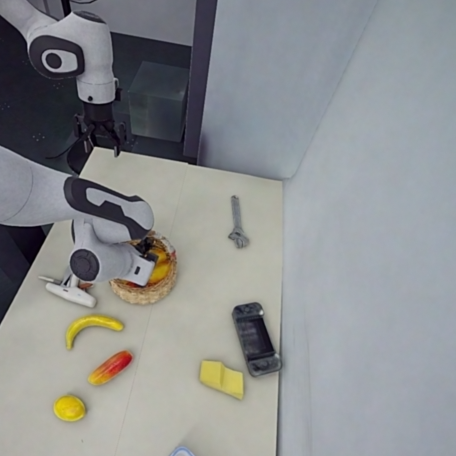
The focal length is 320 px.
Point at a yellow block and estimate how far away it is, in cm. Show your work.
Location: (217, 375)
Endpoints: (200, 368), (243, 385)
Apparent size = √((243 − 200)² + (385 − 368)²) = 46 px
Actual size ≈ 12.0 cm
Distance = focal length × actual size ÷ apparent size = 320 × 12.0 ÷ 46 = 83.5 cm
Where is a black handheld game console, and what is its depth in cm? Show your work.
Location: (254, 352)
Endpoints: (245, 303), (267, 375)
Apparent size = √((267 − 245)² + (375 − 303)²) = 75 px
Actual size ≈ 20.6 cm
Distance = focal length × actual size ÷ apparent size = 320 × 20.6 ÷ 75 = 87.9 cm
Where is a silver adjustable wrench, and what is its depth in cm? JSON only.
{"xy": [239, 236], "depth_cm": 113.5}
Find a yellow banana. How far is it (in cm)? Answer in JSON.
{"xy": [105, 319], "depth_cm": 89.2}
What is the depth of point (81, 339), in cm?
88.7
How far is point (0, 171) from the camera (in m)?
0.425
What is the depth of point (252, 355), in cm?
88.1
